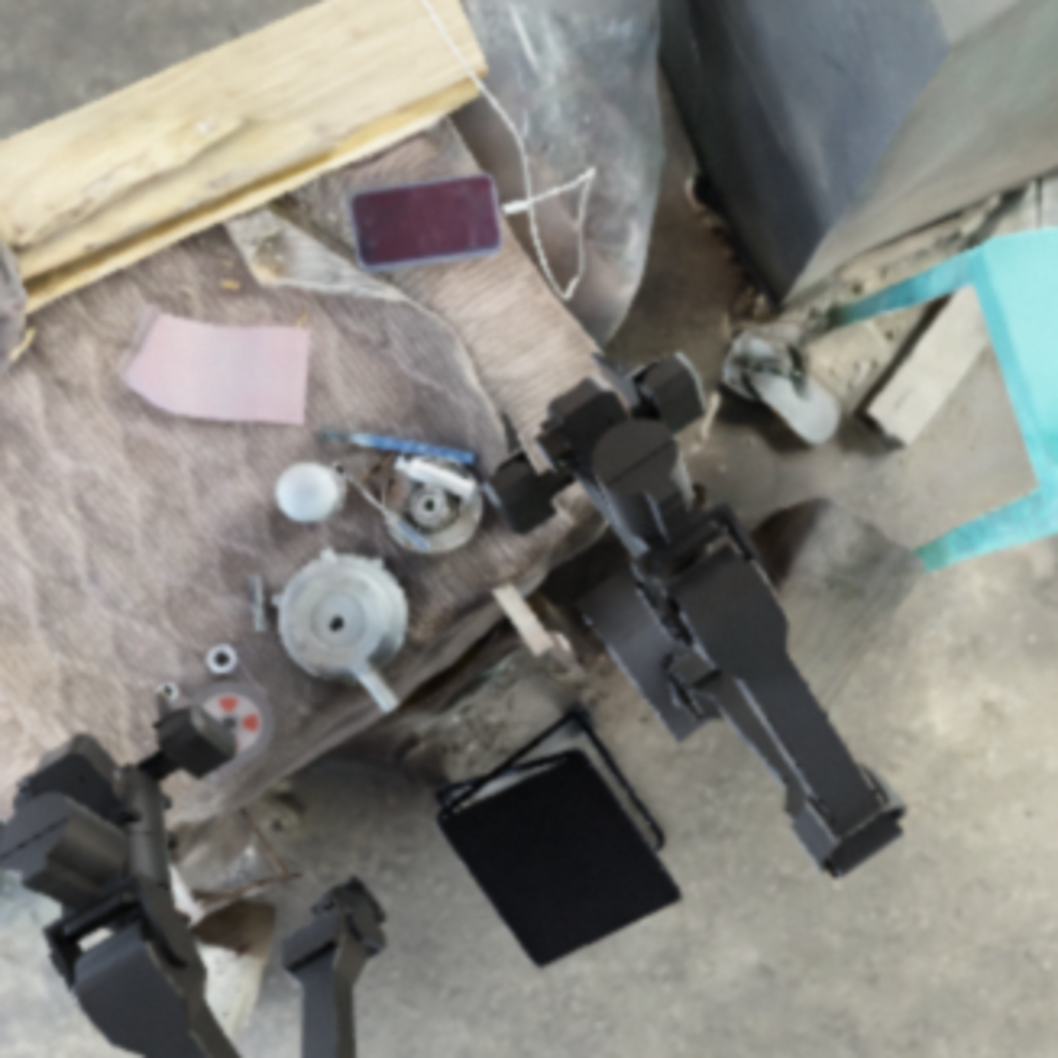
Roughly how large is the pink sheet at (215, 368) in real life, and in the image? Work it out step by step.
Actual size: about 18.5 cm
Edge pixels: (132, 361), (306, 377)
Size in pixels = sqrt((306 - 132)^2 + (377 - 361)^2) = 175 px
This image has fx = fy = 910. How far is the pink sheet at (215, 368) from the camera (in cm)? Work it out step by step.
Distance from the camera = focal length * actual size / size in pixels = 910 * 18.5 / 175 = 96.2 cm
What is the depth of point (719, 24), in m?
1.243
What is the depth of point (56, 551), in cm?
100.8
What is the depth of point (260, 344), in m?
0.994
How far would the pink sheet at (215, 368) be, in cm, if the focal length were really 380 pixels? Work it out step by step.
Distance from the camera = focal length * actual size / size in pixels = 380 * 18.5 / 175 = 40.2 cm
